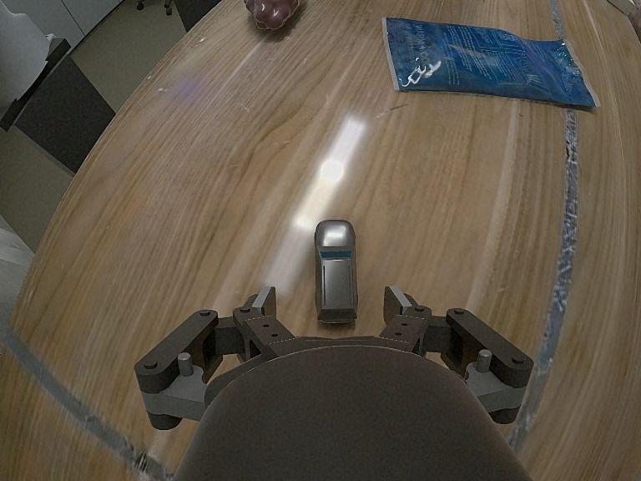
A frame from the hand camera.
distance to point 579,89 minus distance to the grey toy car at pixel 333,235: 5.4 cm
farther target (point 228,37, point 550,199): point 228,37
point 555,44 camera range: 29.9 cm
